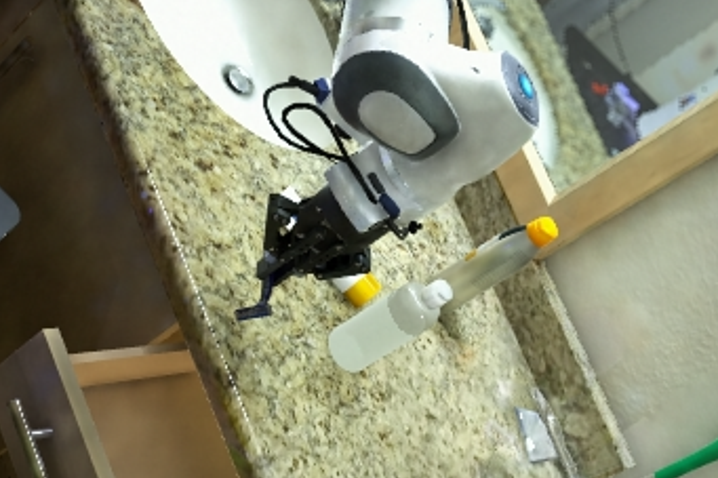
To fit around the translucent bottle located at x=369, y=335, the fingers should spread 6 centimeters.
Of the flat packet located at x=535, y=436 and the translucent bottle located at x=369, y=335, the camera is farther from the flat packet.
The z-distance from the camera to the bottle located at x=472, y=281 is 147 centimeters.
